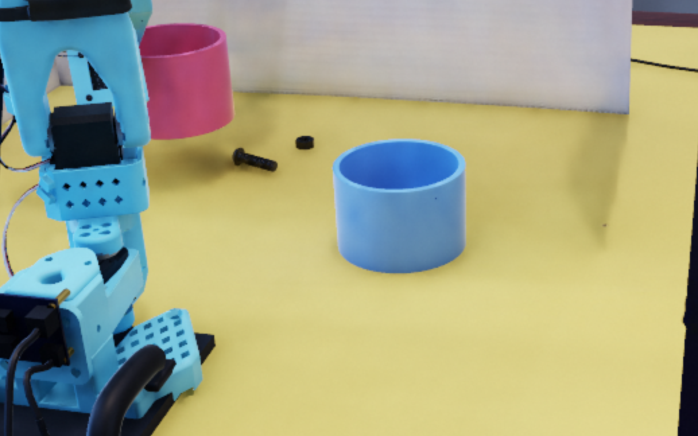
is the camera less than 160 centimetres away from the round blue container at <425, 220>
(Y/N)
Y
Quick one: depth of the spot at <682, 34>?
It's 110.7 centimetres away.
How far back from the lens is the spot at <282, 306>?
Close to 69.3 centimetres.
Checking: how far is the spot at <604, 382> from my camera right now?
60.3 centimetres or so.
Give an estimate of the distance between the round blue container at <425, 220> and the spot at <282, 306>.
roughly 9.8 centimetres
